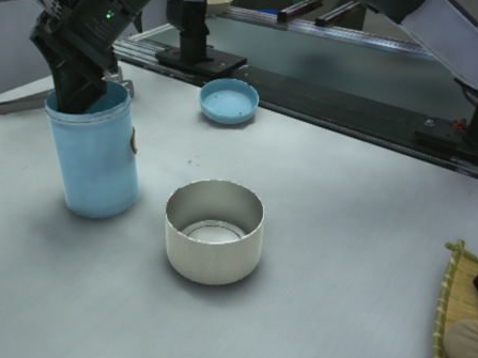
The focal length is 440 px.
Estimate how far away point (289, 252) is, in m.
0.53
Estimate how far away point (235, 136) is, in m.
0.77
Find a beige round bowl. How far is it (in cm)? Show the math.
Location: (229, 211)
Endpoints: (214, 179), (214, 284)
Size in the image = 284 − 179 = 105 px
Real size ≈ 13.1 cm
Depth = focal length × real size ÷ size in the image = 440 × 13.1 ÷ 105 = 54.9 cm
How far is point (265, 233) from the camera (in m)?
0.56
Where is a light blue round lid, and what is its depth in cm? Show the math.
Location: (212, 98)
Endpoints: (200, 101), (258, 101)
Size in the image = 258 − 200 = 58 px
Real size ≈ 11.1 cm
Depth = focal length × real size ÷ size in the image = 440 × 11.1 ÷ 58 = 84.2 cm
